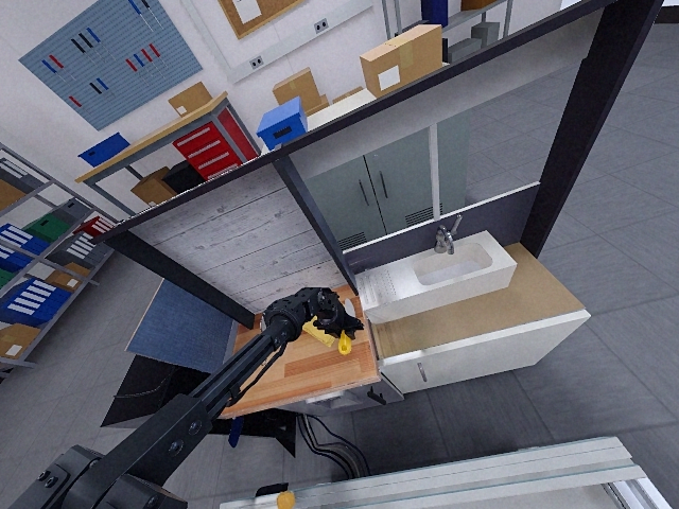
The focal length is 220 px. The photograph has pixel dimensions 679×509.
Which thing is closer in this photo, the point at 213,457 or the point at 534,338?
the point at 534,338

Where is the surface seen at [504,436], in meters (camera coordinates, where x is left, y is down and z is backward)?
(-0.520, 0.573, -0.683)

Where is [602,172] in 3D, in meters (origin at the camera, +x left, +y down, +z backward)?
(-1.359, -0.426, -1.121)

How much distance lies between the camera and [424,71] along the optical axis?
2.851ft

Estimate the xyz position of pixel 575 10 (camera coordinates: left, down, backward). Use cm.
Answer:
(-24.9, -25.8, -22.9)

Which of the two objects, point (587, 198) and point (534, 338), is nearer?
point (534, 338)

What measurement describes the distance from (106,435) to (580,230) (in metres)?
2.660

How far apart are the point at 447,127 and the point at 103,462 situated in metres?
1.139

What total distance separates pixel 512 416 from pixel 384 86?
4.213ft

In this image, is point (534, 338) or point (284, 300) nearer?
point (284, 300)

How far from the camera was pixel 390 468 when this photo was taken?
730 millimetres

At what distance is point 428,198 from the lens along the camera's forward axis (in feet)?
3.665

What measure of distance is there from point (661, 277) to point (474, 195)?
0.779 metres

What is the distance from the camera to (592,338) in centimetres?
74.8

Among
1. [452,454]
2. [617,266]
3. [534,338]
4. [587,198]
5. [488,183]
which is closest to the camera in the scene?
[534,338]

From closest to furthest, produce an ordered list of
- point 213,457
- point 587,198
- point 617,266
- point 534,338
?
point 534,338 < point 617,266 < point 213,457 < point 587,198

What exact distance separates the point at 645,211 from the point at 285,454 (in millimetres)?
1820

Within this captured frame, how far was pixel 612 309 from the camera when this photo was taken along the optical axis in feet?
2.549

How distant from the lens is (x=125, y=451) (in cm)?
13.7

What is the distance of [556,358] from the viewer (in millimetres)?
749

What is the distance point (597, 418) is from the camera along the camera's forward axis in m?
0.639

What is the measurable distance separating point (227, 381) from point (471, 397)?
35.35 inches

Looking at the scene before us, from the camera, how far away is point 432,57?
2.758ft
